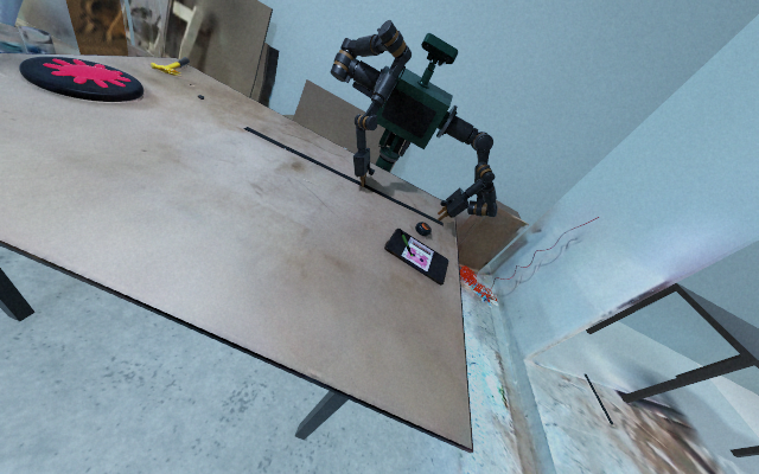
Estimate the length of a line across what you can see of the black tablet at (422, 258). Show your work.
Physical size ≈ 25.8 cm
Endpoints: (390, 237), (445, 273)
Size in pixels = sqrt((445 - 390)^2 + (273 - 237)^2) = 66 px
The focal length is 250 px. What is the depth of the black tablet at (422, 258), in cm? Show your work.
Depth = focal length * physical size / size in pixels = 250 * 25.8 / 66 = 97.7 cm
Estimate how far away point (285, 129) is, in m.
1.304
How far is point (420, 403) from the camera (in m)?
0.593
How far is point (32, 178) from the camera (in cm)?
58.4
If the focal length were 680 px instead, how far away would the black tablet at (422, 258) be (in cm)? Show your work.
Depth = focal length * physical size / size in pixels = 680 * 25.8 / 66 = 265.8 cm
